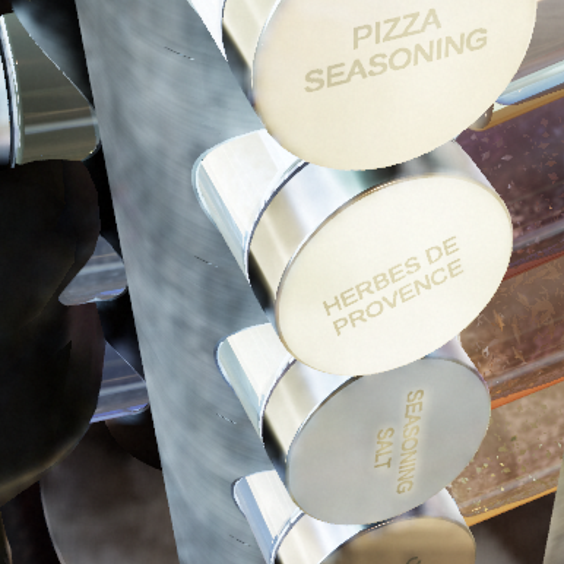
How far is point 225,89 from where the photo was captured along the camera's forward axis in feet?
0.906

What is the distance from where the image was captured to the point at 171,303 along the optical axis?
343mm

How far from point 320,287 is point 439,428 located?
66mm

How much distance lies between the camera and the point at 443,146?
0.280m

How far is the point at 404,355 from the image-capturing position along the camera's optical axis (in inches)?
11.71

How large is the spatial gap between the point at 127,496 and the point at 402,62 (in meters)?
0.288

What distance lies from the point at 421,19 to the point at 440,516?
0.157 metres

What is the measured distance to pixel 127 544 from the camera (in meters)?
0.496

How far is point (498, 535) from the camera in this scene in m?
0.494

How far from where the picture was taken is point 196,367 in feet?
1.169

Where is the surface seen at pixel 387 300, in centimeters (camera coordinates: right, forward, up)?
(1.8, 28.6, -0.3)

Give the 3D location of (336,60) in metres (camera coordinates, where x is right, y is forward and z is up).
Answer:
(0.008, 0.235, 0.030)

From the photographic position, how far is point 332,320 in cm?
28.4

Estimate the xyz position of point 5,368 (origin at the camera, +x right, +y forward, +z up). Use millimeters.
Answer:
(-69, 431, -22)

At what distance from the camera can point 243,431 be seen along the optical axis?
367mm
